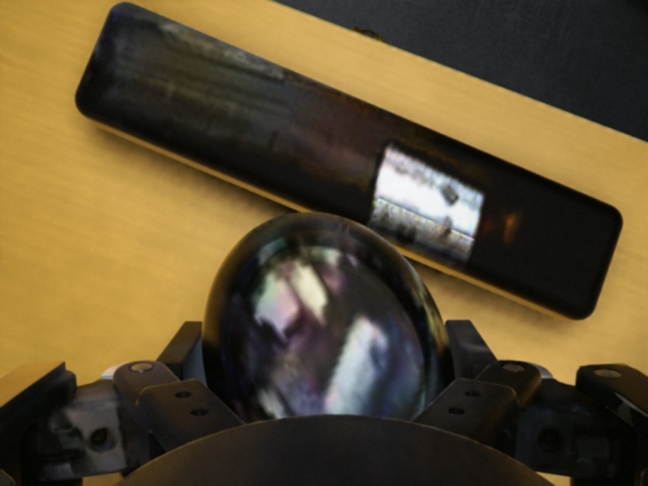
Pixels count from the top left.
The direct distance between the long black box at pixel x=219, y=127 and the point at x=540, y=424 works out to 14.7 centimetres.
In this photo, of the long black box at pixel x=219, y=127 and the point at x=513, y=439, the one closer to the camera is the point at x=513, y=439.
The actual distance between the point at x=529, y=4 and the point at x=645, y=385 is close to 102.2 centimetres.
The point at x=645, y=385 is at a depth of 13.8 centimetres.
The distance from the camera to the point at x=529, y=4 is 104.9 centimetres.
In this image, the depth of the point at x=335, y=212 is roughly 24.2 centimetres.
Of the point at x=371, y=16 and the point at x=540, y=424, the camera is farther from the point at x=371, y=16.
